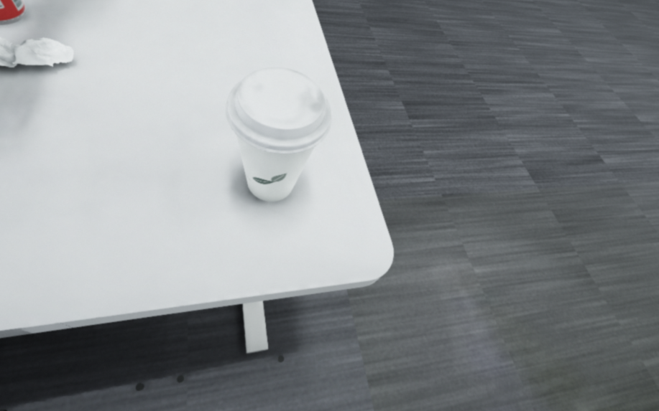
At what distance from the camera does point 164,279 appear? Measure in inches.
11.7 inches.
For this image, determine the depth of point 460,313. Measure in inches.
46.0 inches.
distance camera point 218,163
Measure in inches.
14.6 inches.
